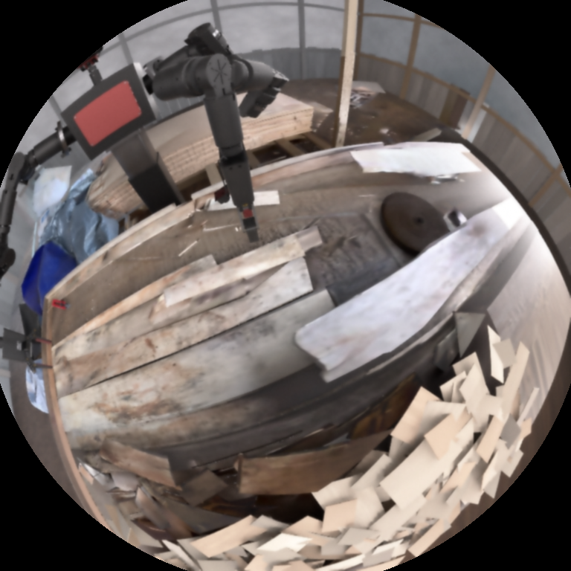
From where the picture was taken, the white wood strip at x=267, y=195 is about 58 cm away.
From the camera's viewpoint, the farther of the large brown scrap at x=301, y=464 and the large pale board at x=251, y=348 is the large pale board.
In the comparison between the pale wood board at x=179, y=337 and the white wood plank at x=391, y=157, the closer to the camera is the pale wood board.
